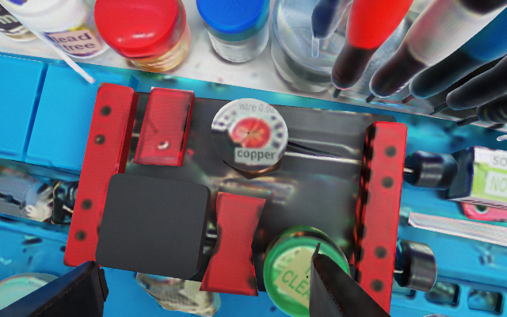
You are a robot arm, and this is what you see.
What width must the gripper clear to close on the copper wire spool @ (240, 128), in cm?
2.7
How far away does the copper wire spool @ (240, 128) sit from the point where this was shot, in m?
0.118
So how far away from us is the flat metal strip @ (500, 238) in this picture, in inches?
5.6
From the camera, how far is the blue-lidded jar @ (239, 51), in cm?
14.9
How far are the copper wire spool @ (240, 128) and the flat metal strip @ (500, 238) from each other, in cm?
12.5
